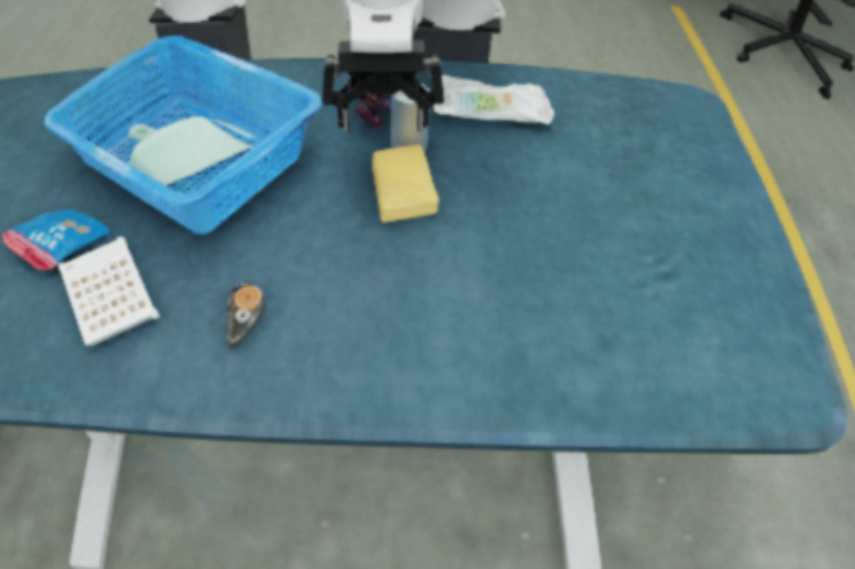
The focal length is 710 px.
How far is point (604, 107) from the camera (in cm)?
108.7
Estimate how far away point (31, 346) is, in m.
0.796
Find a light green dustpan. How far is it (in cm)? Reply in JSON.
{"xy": [183, 156], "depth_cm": 95.2}
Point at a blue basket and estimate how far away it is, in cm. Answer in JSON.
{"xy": [194, 203], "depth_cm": 79.4}
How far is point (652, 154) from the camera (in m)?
1.028
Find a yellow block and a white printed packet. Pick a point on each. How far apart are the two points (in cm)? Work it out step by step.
Yellow block: pixel (403, 192), depth ≈ 91.1 cm
White printed packet: pixel (98, 307), depth ≈ 81.2 cm
Difference in the image plane ≈ 40.1 cm
Depth difference = 91.1 - 81.2 = 9.9 cm
Straight-line distance = sqrt(difference in the image plane^2 + depth difference^2) = sqrt(40.1^2 + 9.9^2) = 41.3 cm
